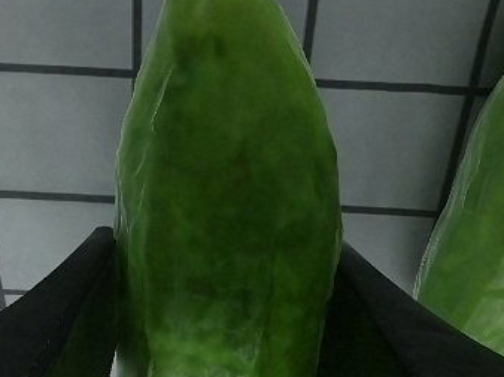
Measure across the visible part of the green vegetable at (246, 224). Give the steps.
Physical span ≈ 4.3 cm
Opposite edges: (113, 224), (342, 224)
Span in the image = 342 − 113 = 229 px
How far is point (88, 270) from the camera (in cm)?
9.4
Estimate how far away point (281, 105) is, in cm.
7.9
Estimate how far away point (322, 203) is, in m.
0.085
